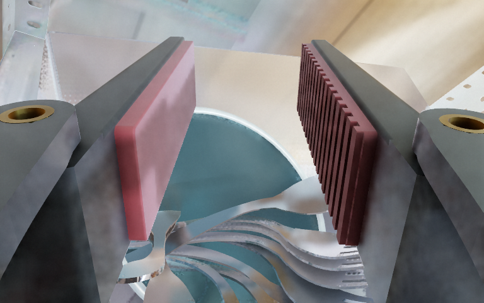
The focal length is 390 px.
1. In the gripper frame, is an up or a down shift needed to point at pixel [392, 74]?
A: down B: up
A
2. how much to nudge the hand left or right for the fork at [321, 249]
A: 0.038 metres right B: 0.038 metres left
A
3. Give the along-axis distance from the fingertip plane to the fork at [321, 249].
0.035 metres
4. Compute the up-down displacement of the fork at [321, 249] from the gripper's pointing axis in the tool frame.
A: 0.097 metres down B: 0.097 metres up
A
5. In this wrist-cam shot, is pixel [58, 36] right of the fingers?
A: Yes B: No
B
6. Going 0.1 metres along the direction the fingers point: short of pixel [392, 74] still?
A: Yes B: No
A
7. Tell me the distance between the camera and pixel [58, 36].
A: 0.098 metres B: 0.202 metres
B
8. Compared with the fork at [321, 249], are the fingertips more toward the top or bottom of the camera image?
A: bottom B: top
B
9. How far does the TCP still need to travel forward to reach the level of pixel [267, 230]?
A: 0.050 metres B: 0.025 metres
A
